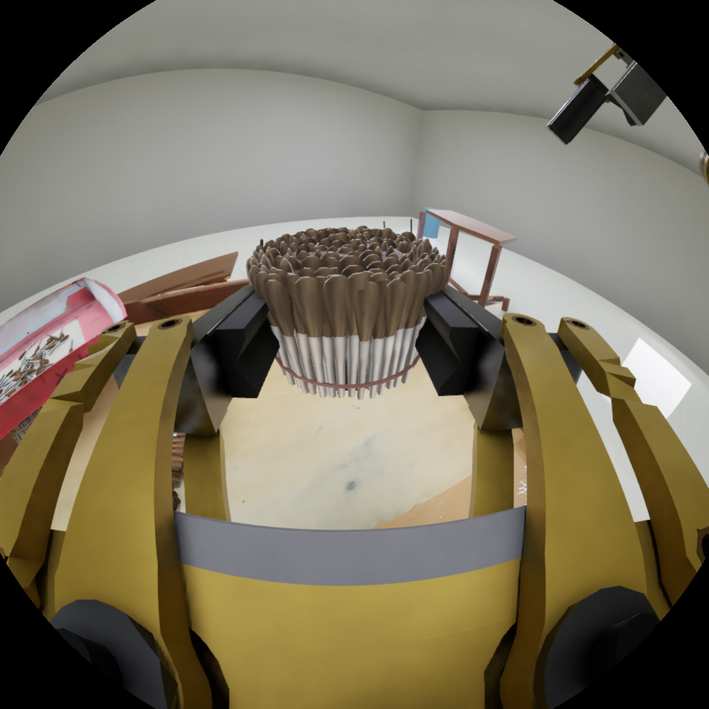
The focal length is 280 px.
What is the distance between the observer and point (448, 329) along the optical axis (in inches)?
2.55

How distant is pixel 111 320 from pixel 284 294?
38.9 cm

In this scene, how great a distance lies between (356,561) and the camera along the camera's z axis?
18 mm

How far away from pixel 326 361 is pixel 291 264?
1.34 inches

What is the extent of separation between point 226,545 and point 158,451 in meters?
0.011

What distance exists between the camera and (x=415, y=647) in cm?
1.1

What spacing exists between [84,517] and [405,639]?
0.087 feet

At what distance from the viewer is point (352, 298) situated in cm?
7.3

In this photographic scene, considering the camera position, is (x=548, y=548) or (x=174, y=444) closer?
(x=548, y=548)

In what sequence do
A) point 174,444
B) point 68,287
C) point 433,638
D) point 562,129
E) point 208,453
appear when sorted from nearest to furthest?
point 433,638
point 208,453
point 562,129
point 174,444
point 68,287

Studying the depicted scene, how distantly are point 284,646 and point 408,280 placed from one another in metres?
0.078

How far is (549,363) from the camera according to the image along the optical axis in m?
0.036

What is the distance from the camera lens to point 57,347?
227 millimetres

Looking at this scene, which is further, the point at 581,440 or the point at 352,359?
the point at 352,359

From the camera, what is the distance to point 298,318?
3.22 inches

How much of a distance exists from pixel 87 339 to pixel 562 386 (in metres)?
0.436

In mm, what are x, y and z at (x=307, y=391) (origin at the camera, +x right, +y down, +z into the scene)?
(-18, 14, 106)

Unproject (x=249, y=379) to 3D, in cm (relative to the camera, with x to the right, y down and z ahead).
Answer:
(-2.7, 0.6, 6.9)

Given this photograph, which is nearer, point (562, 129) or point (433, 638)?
point (433, 638)

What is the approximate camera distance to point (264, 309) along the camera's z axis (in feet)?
0.258

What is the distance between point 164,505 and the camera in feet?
0.059

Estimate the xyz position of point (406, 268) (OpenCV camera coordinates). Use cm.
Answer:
(1.7, -2.8, 8.6)

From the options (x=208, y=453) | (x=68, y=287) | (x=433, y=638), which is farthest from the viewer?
(x=68, y=287)
